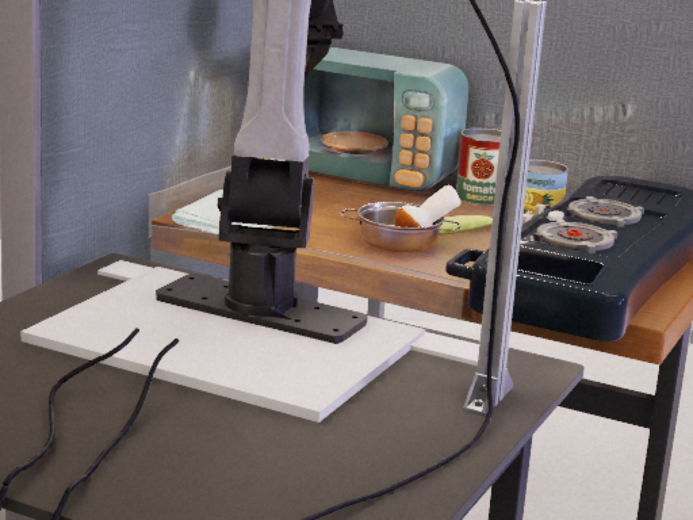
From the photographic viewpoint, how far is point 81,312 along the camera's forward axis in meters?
1.278

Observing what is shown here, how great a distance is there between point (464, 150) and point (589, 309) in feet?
1.516

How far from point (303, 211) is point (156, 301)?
17.2 cm

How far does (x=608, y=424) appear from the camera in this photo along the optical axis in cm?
274.7

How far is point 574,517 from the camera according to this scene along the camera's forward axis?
237.4cm

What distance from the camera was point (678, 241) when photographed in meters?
1.492

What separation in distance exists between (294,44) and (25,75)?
278 millimetres

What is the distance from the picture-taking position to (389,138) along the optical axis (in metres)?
1.858

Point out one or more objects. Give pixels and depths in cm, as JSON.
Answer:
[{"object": "brown plate", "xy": [364, 142], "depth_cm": 182.9}, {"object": "mushroom", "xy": [405, 214], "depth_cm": 151.3}, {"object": "silver pot", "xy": [376, 226], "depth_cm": 150.6}]

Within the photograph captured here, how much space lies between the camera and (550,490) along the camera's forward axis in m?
2.463

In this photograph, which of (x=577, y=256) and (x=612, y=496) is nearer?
(x=577, y=256)

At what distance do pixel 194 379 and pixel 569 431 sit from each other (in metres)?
1.670

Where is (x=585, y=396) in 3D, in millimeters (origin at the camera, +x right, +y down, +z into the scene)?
(307, 175, 1767)

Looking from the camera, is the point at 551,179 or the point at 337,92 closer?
the point at 551,179

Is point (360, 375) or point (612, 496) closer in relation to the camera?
point (360, 375)

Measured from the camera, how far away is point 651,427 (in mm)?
1722

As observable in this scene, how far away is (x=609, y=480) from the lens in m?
2.518

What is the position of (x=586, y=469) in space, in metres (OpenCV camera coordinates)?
(0.447, 0.389, 2.554)
